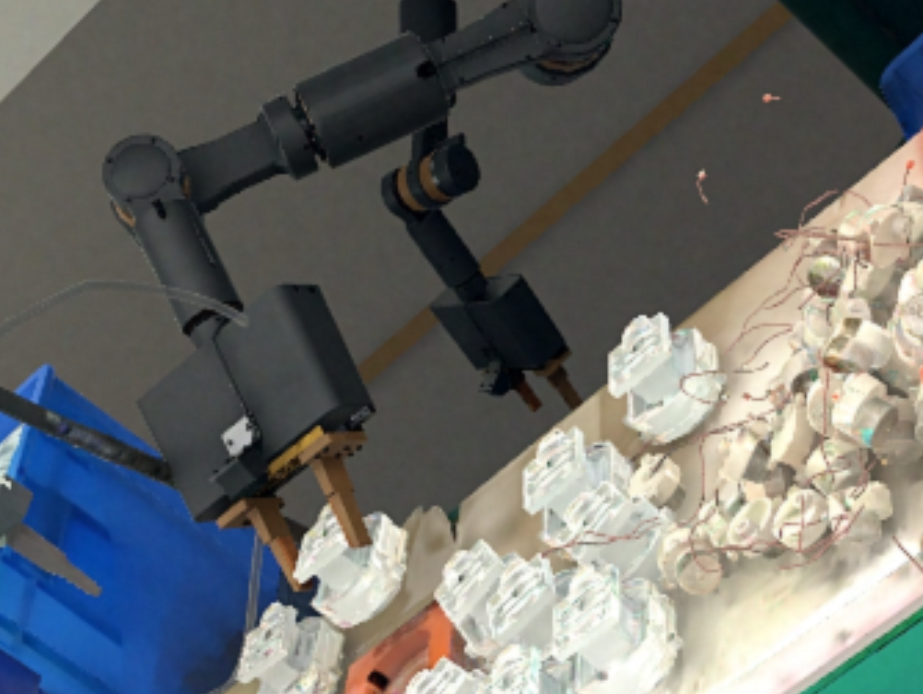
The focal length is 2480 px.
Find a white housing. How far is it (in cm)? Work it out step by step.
Position in the image: (377, 565)
Edge pixels: (318, 610), (385, 514)
Apparent span = sqrt((385 - 318)^2 + (610 - 514)^2) = 117 px
Actual span: about 7.2 cm
Depth = focal length * actual span / apparent span = 2480 * 7.2 / 117 = 152.6 cm
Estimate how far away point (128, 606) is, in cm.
204.9
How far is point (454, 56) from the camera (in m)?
1.628
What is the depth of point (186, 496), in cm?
154.8
